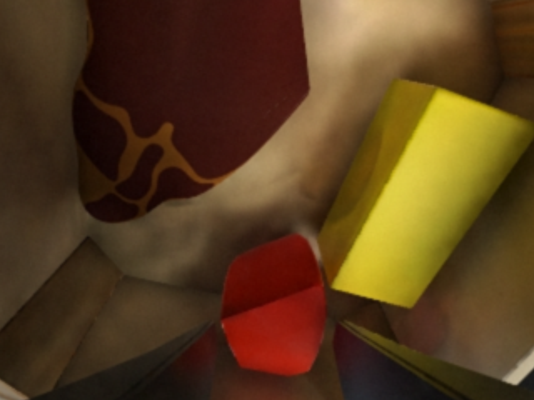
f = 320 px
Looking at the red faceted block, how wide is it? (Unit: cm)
Close to 3.1 centimeters.
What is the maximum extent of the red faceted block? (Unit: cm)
Somewhere around 4.4 centimeters.
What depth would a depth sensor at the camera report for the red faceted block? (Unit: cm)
Around 9.2 centimeters.
